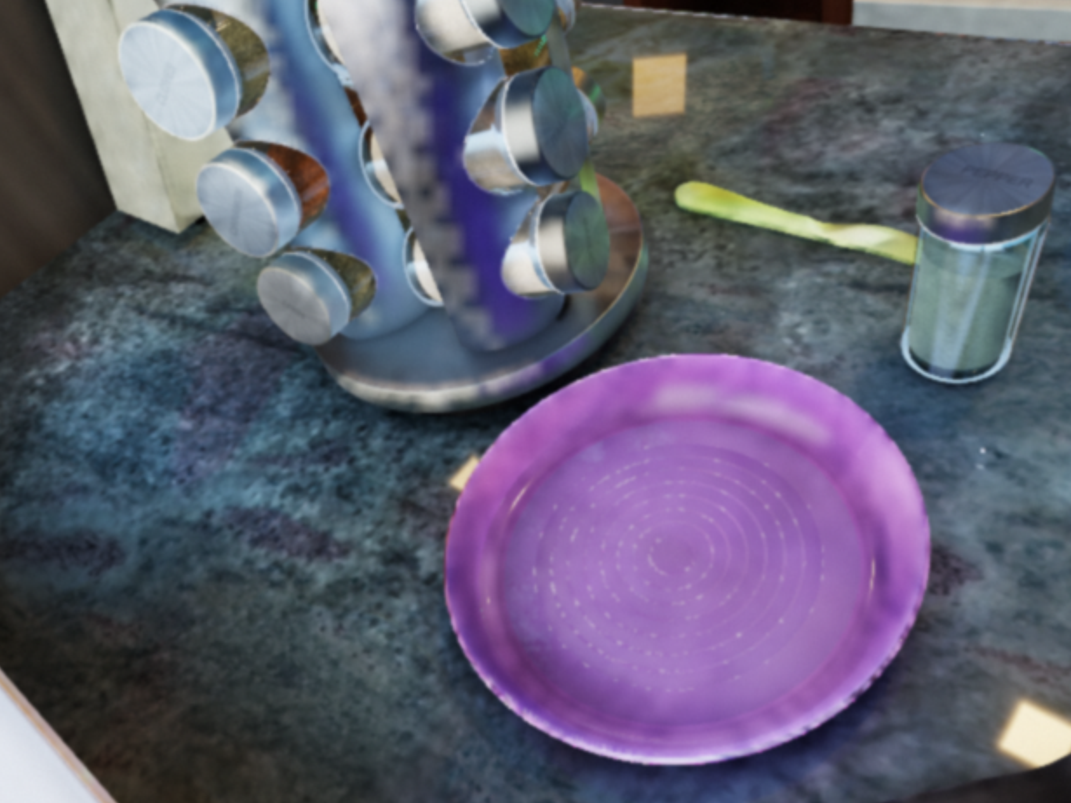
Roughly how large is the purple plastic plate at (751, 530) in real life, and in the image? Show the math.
Physical size ≈ 18.7 cm
Edges: (444, 559), (929, 559)
Size in the image = 929 − 444 = 485 px
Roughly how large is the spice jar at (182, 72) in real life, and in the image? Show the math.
Physical size ≈ 5.4 cm
Edges: (133, 97), (257, 35)
Size in the image = √((257 − 133)² + (97 − 35)²) = 139 px
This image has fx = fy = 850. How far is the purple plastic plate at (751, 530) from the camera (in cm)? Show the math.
Distance = focal length × physical size ÷ size in the image = 850 × 18.7 ÷ 485 = 32.8 cm
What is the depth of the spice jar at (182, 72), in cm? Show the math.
Distance = focal length × physical size ÷ size in the image = 850 × 5.4 ÷ 139 = 33.0 cm
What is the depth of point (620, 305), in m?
0.421
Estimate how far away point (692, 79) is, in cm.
57.5
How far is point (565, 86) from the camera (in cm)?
33.9
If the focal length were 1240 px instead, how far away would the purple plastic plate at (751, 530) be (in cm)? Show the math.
Distance = focal length × physical size ÷ size in the image = 1240 × 18.7 ÷ 485 = 47.8 cm
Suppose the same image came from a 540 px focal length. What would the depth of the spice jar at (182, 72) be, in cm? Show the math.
Distance = focal length × physical size ÷ size in the image = 540 × 5.4 ÷ 139 = 21.0 cm
